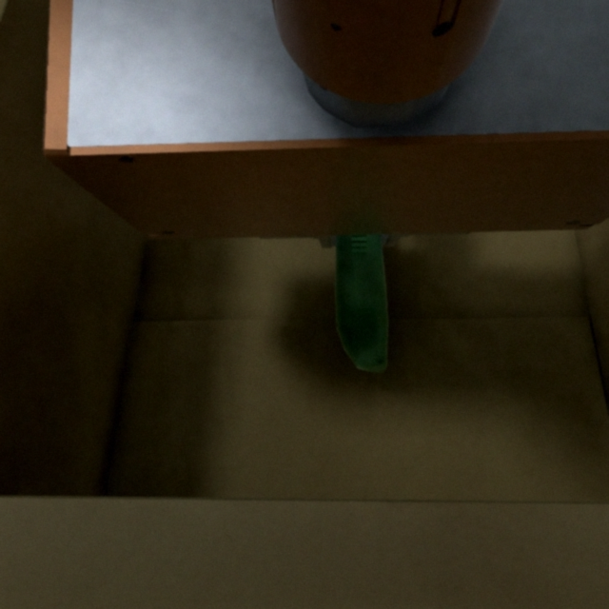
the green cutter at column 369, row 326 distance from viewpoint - 10.7 inches
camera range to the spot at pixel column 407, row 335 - 12.2 inches
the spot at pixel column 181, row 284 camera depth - 13.2 inches
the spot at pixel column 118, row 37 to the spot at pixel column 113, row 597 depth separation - 2.1 inches
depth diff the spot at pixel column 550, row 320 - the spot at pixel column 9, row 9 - 4.0 inches
